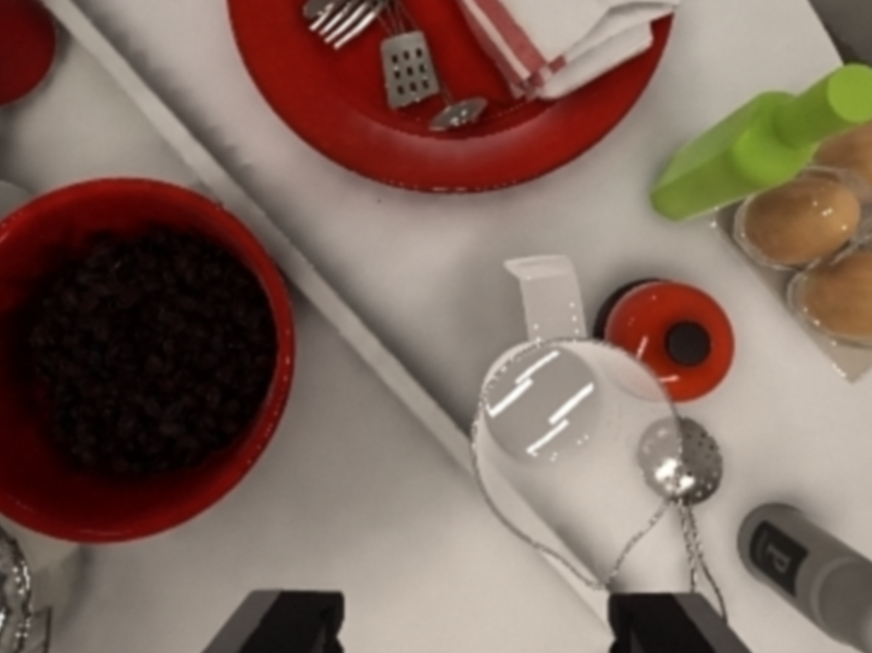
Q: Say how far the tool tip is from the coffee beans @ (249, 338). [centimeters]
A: Approximately 18.9 cm.
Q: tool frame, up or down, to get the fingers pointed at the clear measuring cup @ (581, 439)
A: Down.
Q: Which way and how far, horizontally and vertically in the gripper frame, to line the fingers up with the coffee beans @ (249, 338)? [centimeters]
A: Left by 11.2 cm / up by 4.2 cm.
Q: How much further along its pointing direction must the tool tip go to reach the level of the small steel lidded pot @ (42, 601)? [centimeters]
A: Approximately 14.9 cm.
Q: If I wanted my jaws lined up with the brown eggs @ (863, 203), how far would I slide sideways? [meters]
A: Right by 0.172 m.
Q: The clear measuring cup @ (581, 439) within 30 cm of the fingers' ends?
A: Yep.
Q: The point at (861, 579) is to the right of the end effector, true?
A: Yep.
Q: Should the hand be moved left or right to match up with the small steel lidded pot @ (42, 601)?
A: Left.
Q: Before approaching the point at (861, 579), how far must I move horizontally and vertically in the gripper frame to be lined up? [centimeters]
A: Right by 16.7 cm / down by 6.0 cm.
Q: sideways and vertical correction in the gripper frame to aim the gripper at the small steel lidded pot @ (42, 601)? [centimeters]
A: Left by 21.0 cm / down by 8.6 cm.
